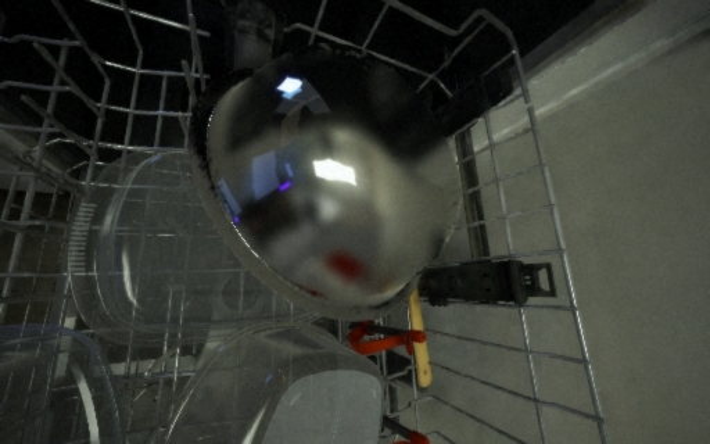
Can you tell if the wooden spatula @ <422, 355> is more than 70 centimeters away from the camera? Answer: no
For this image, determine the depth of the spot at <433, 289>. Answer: 34.3 centimeters
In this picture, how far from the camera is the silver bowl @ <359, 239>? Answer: 16.9 centimeters
